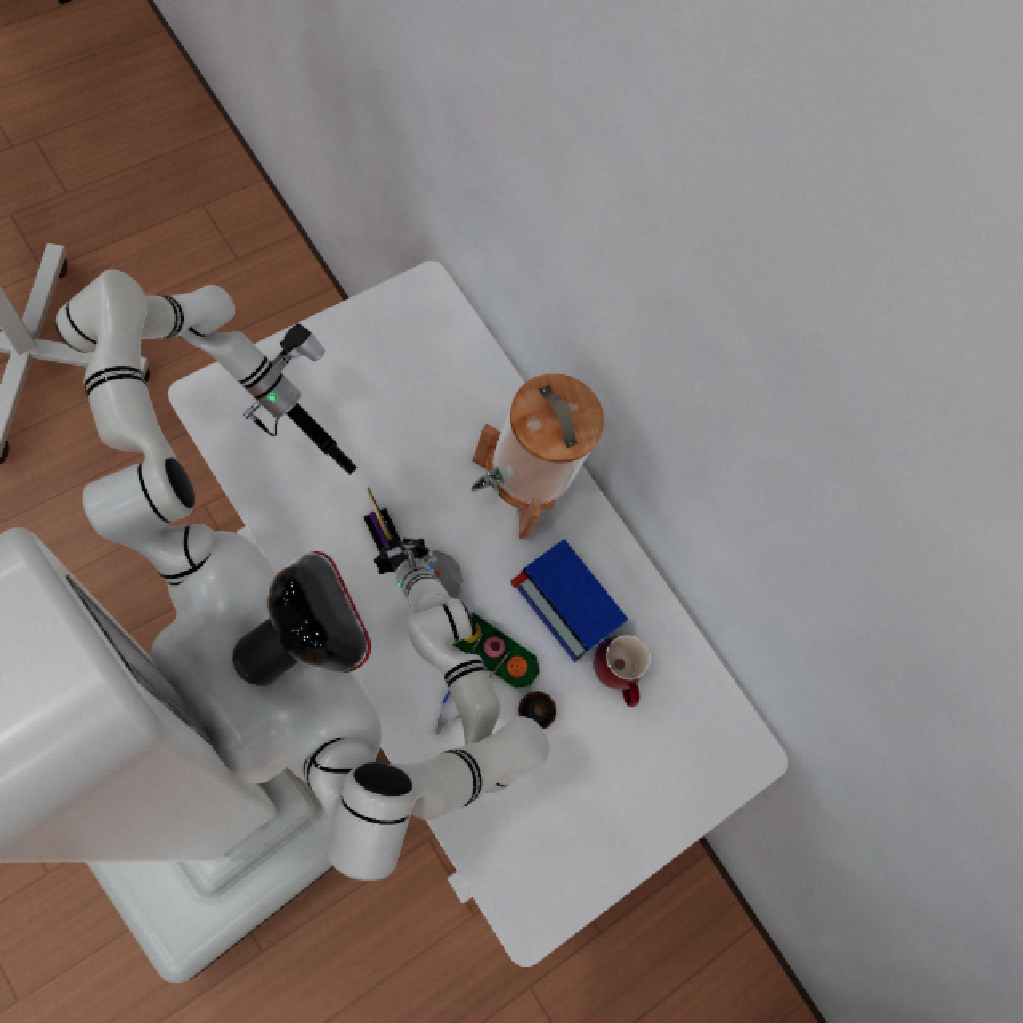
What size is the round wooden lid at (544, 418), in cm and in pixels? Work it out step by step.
Real span ≈ 15.2 cm
Edges: (510, 418), (603, 418)
Span in the image = 603 - 510 = 93 px
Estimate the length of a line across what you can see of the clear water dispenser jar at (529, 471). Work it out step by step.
Real span ≈ 14.0 cm
Edges: (494, 453), (565, 490)
Span in the image = sqrt((565 - 494)^2 + (490 - 453)^2) = 80 px
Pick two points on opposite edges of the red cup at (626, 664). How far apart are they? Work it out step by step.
Real span ≈ 9.8 cm
Edges: (608, 687), (644, 644)
Span in the image = sqrt((644 - 608)^2 + (687 - 644)^2) = 56 px
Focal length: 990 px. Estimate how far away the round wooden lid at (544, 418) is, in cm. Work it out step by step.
Depth = focal length * real span / span in the image = 990 * 15.2 / 93 = 161.8 cm
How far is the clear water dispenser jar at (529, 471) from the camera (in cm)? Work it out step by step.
Depth = focal length * real span / span in the image = 990 * 14.0 / 80 = 173.2 cm
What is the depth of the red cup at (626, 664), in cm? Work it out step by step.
Depth = focal length * real span / span in the image = 990 * 9.8 / 56 = 173.2 cm
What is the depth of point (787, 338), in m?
1.22
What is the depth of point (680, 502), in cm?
166.9
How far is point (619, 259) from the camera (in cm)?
145.7
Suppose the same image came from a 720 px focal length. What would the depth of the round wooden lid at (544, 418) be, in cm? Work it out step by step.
Depth = focal length * real span / span in the image = 720 * 15.2 / 93 = 117.7 cm
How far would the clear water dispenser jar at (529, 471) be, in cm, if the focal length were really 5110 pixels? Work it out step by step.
Depth = focal length * real span / span in the image = 5110 * 14.0 / 80 = 894.2 cm
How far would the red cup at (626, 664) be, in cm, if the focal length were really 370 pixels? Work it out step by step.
Depth = focal length * real span / span in the image = 370 * 9.8 / 56 = 64.8 cm
